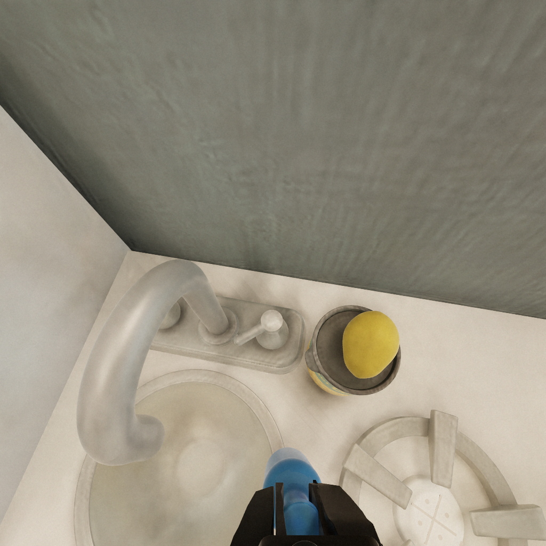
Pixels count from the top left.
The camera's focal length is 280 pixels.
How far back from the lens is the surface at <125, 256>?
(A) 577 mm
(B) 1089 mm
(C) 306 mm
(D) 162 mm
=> C
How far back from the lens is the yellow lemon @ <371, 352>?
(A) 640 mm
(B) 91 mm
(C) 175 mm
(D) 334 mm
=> C
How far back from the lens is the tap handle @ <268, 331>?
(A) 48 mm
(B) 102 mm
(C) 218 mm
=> C
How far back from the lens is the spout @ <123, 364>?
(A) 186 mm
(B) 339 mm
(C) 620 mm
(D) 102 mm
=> D
